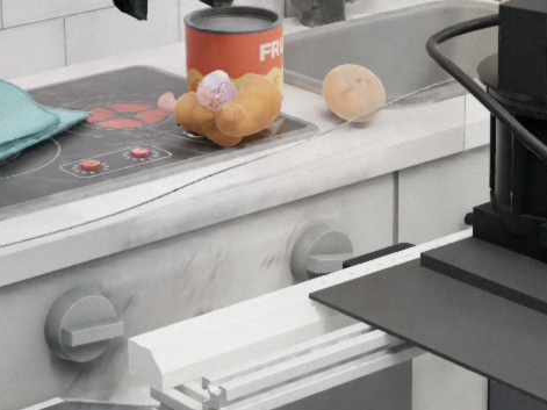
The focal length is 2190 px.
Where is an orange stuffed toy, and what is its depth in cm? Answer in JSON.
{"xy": [225, 107], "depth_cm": 132.8}
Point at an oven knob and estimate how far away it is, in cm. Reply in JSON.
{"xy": [80, 338], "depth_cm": 122.6}
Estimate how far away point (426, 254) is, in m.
1.199
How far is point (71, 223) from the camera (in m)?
1.240
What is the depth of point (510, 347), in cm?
110.0
